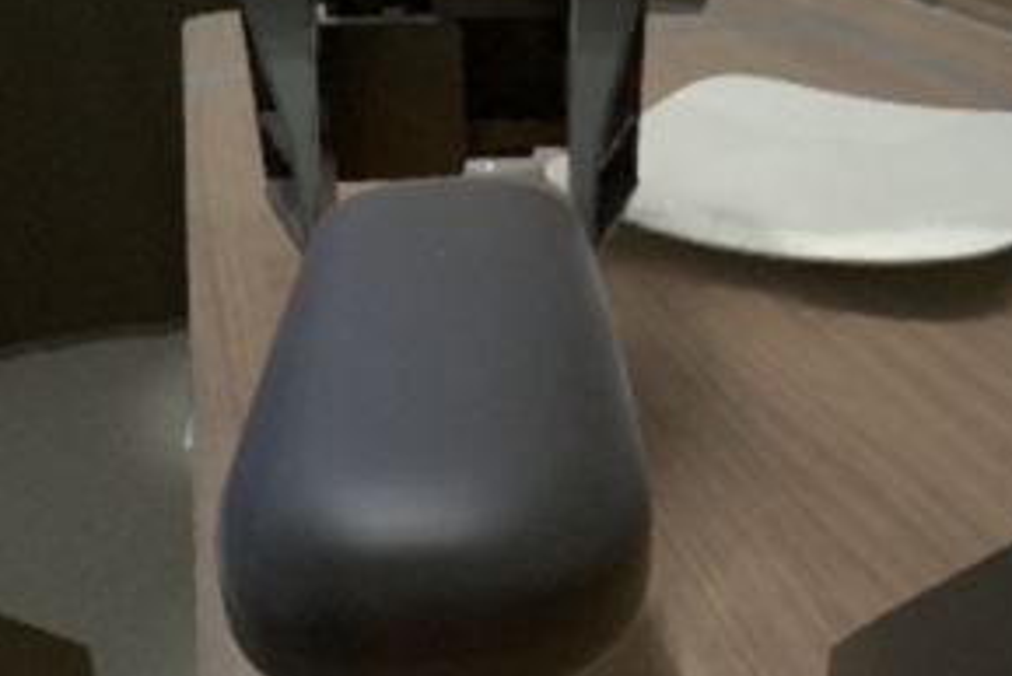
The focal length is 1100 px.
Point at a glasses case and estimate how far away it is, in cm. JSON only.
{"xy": [446, 316], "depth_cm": 19.6}
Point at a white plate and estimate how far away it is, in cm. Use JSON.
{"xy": [856, 173], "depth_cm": 52.9}
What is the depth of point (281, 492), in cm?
15.3
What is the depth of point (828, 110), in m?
0.587
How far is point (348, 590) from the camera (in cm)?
14.3
